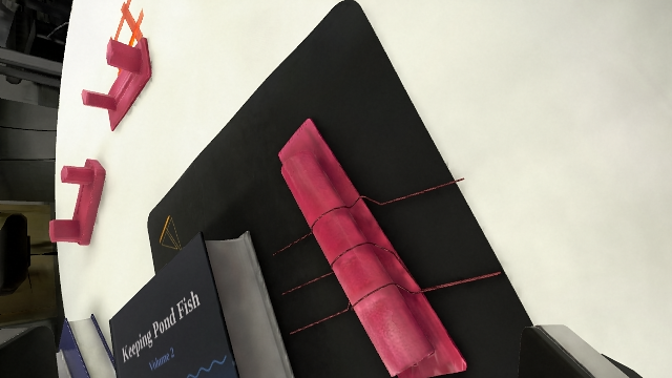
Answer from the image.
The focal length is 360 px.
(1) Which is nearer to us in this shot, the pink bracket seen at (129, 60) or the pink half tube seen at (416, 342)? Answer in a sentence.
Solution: The pink bracket seen at (129, 60) and the pink half tube seen at (416, 342) differ in depth, and the closer of them is the pink half tube.
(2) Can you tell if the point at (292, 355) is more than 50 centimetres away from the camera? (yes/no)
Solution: No
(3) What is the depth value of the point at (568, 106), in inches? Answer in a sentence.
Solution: The distance from the camera to the point at (568, 106) is 7 inches.
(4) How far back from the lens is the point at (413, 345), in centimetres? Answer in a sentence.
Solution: Relative to the camera, the point at (413, 345) sits at a depth of 19 centimetres.
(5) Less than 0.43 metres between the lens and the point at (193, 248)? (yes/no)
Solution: Yes
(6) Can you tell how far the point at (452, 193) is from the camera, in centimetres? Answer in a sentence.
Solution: The point at (452, 193) is at a depth of 21 centimetres.
